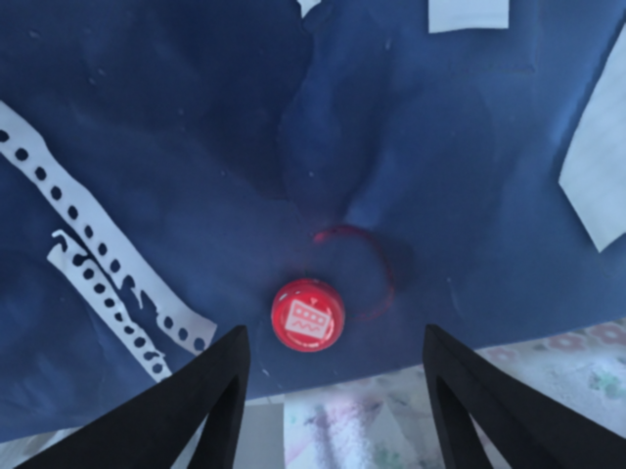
Find how much deeper the short perforated strip @ x=77, y=273 is than pixel x=262, y=76 in this image. Reply in plain English.
=> That's about 1.3 inches.
Find how much deeper pixel x=420, y=350 is than pixel x=384, y=196 in this image. Reply in plain English.
=> That's about 1.5 inches.
Find how much deeper the red short cylinder @ x=299, y=320 is than pixel x=483, y=108 in this image. Reply in plain English.
=> That's about 1.0 inches.
Find how much deeper pixel x=326, y=233 is than pixel x=182, y=429 in this image. Reply in plain English.
=> That's about 4.1 inches.
